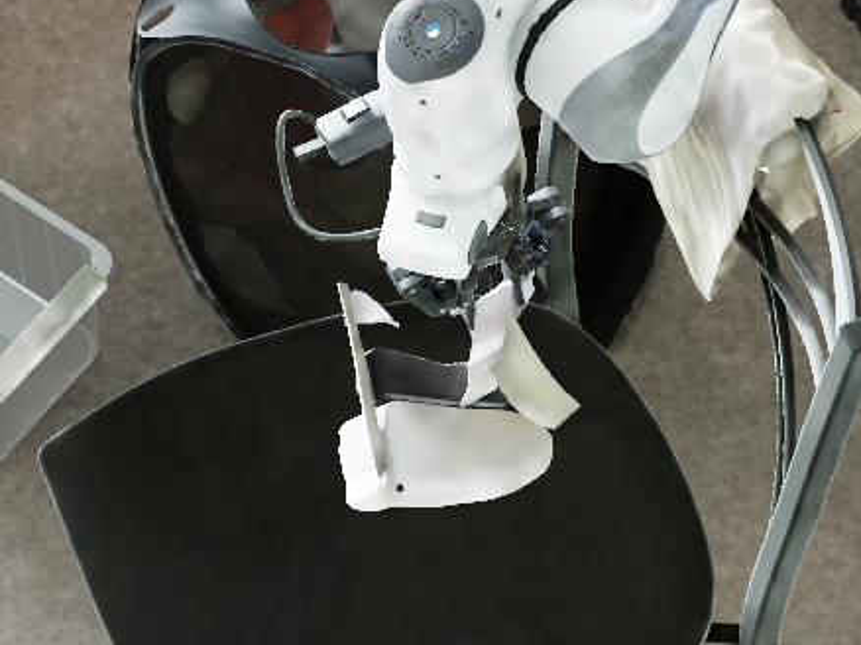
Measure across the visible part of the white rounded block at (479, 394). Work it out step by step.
Real span ≈ 15.2 cm
Opposite edges: (359, 397), (565, 392)
Span in the image = √((565 − 359)² + (397 − 392)²) = 206 px
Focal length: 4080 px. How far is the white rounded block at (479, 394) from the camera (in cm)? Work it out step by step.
Distance = focal length × real span / span in the image = 4080 × 15.2 / 206 = 301.0 cm
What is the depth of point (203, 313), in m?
3.868
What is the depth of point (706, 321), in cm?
384.1
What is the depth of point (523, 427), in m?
3.054
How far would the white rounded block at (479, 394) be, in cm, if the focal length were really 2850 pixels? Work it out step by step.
Distance = focal length × real span / span in the image = 2850 × 15.2 / 206 = 210.3 cm
